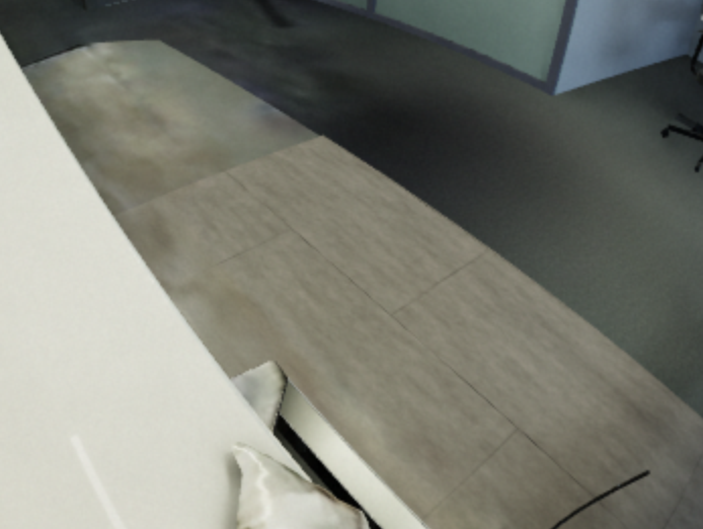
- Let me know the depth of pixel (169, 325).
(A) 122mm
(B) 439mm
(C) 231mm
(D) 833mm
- C
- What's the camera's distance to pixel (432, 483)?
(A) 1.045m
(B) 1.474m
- A
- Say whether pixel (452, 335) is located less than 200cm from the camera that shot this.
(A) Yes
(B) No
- A
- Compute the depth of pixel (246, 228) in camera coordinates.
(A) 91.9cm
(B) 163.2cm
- B
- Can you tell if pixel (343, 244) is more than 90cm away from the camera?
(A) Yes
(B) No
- A
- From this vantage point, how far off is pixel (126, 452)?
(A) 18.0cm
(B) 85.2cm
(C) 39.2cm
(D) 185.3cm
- A
